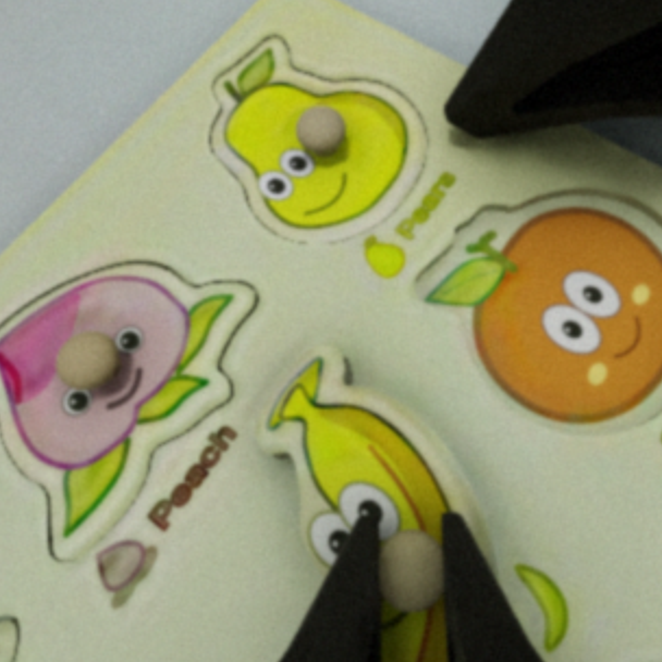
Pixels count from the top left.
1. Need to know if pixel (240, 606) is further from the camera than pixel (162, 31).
No.
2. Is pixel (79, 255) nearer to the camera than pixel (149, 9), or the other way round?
Pixel (79, 255).
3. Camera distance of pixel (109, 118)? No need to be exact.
17 cm.
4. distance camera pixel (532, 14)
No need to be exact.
10 cm.
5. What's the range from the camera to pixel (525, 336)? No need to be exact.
13 cm.
